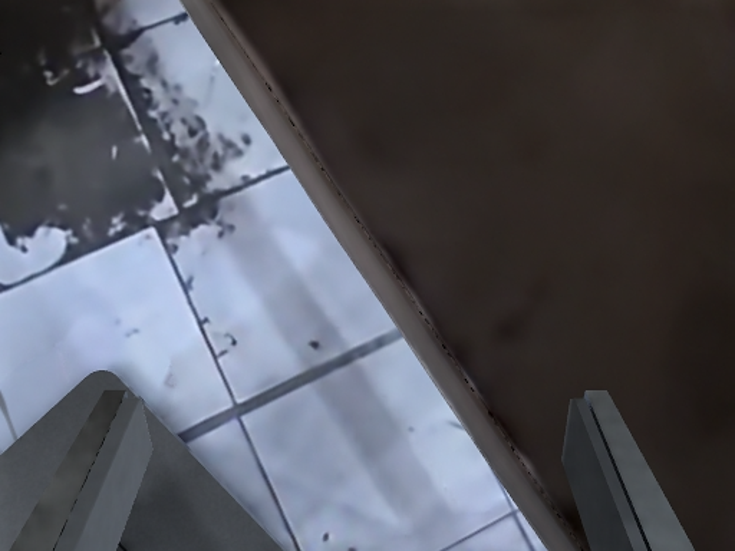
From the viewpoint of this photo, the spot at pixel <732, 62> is 0.248 metres away.
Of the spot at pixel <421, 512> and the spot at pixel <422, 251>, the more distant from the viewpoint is the spot at pixel <421, 512>.
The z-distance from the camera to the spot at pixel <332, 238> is 1.046 metres.
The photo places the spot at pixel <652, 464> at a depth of 0.216 metres.
